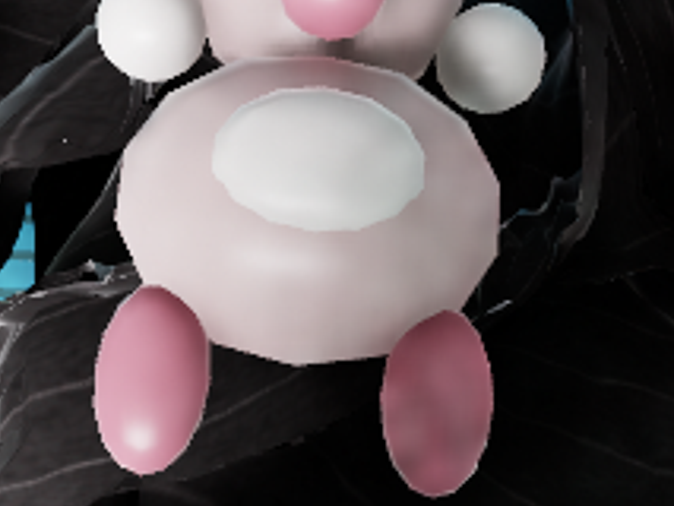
distance camera to the surface at [492, 279]	120 mm.
more distant: the surface at [492, 203] or the surface at [586, 333]	The surface at [586, 333].
sensor-to-surface at [238, 339] distance	95 mm.
the surface at [371, 49] depth estimate	99 mm.
camera-to-surface at [425, 147] distance	92 mm.
